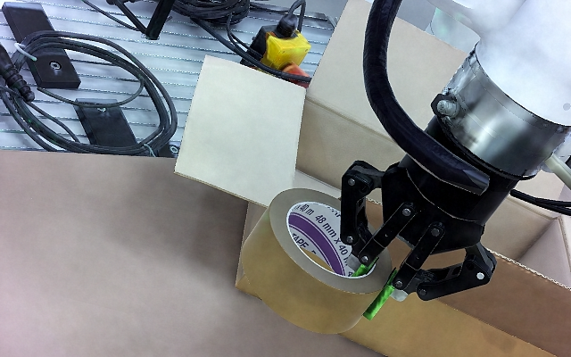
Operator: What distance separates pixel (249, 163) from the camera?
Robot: 1129mm
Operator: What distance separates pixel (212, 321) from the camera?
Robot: 1098mm
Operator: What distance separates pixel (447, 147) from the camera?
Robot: 780mm
